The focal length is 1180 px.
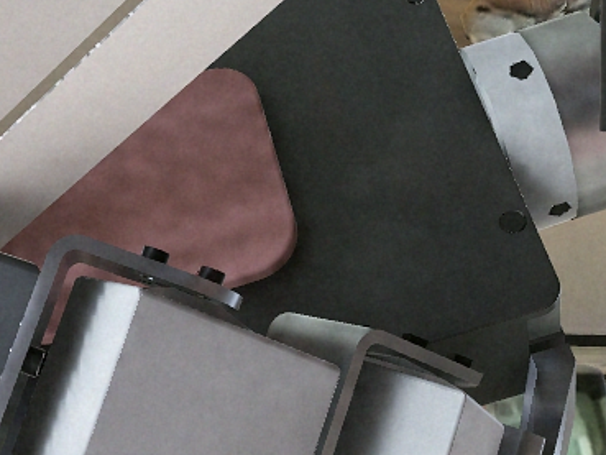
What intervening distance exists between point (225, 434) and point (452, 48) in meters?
0.134

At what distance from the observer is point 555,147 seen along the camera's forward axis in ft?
0.825

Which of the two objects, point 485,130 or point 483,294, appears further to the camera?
point 485,130

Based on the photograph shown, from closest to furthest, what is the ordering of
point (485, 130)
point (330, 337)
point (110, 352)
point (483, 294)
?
point (110, 352) < point (330, 337) < point (483, 294) < point (485, 130)

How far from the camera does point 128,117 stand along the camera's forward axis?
165mm

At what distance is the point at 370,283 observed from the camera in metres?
0.238

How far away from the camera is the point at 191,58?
159mm

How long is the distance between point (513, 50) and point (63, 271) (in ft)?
0.432

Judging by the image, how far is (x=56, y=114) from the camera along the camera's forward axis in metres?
0.160

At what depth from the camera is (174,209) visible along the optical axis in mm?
252

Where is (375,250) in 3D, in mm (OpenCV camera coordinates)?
(15, 5, 242)

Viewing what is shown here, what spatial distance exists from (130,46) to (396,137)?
11.1 cm

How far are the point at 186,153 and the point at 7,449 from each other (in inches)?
2.92

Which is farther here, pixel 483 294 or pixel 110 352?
pixel 483 294

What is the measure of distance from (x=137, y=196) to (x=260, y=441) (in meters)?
0.105

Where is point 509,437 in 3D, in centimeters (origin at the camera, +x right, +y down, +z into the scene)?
(3.7, 3.7, 21.3)

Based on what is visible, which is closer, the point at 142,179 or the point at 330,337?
the point at 330,337

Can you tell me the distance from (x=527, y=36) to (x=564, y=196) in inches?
1.42

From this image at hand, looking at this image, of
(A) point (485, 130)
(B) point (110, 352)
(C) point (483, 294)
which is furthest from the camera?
(A) point (485, 130)

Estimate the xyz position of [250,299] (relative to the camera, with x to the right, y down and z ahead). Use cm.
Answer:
(-1.1, 1.5, 24.1)

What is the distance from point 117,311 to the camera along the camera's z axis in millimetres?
154

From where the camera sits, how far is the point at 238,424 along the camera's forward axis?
0.526 feet

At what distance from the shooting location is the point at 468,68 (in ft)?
0.858
